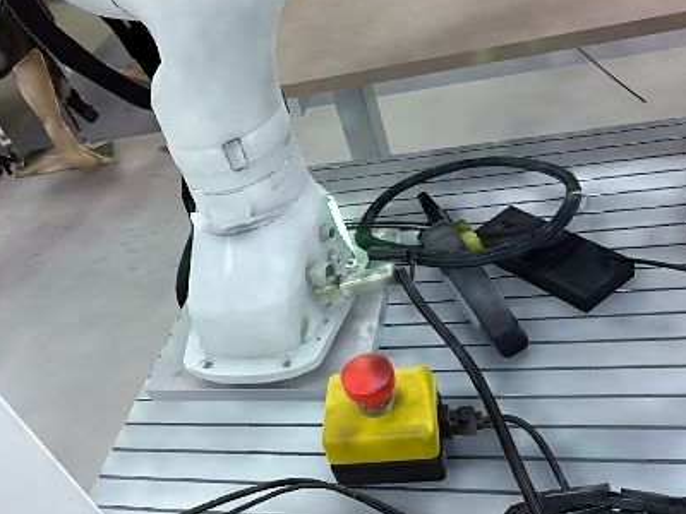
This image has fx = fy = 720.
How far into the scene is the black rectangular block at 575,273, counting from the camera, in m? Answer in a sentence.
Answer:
From where the picture was taken, the black rectangular block at 575,273 is about 0.660 m away.
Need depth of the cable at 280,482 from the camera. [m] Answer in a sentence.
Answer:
In this image, the depth of the cable at 280,482 is roughly 0.491 m.
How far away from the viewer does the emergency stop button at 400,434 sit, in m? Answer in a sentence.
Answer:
The scene depth at the emergency stop button at 400,434 is 0.519 m.
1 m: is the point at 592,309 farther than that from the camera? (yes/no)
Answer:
no
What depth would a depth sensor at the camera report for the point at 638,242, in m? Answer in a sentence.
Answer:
The estimated depth of the point at 638,242 from the camera is 0.699 m.
